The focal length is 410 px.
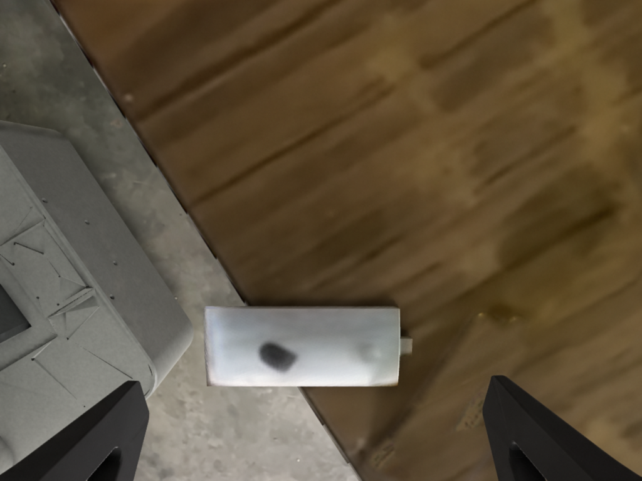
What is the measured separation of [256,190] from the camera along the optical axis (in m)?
0.129

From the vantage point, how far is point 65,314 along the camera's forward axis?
0.618 metres

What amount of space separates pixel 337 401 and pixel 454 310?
5.1 centimetres

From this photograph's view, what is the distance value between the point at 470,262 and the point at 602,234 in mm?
43

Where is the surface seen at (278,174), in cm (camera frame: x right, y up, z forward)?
(-1.3, 2.1, 12.9)

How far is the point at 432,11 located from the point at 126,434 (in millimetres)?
141

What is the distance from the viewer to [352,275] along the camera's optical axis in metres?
0.134

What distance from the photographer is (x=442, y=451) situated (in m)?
0.143

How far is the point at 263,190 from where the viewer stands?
0.424ft

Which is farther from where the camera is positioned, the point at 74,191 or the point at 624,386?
the point at 74,191

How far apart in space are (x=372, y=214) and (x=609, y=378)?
99 millimetres

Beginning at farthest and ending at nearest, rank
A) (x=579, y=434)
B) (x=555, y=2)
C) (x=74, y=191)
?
(x=74, y=191) > (x=555, y=2) > (x=579, y=434)

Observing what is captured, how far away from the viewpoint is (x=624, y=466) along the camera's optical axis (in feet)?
0.221

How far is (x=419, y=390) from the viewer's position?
0.459ft

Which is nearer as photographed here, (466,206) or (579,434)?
(579,434)

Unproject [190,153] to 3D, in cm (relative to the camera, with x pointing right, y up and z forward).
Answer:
(-4.1, 2.7, 12.8)

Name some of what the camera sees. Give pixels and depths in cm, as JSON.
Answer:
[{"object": "silvery-white rectangular block", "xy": [313, 335], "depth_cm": 13.0}]

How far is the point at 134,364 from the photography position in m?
0.629
